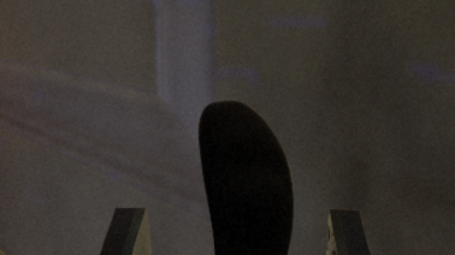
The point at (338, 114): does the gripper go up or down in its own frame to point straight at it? The gripper should go up.
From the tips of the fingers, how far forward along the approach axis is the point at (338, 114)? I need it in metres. It's 0.051 m.
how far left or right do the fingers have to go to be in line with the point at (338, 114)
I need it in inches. 1.2 in to the right or so.
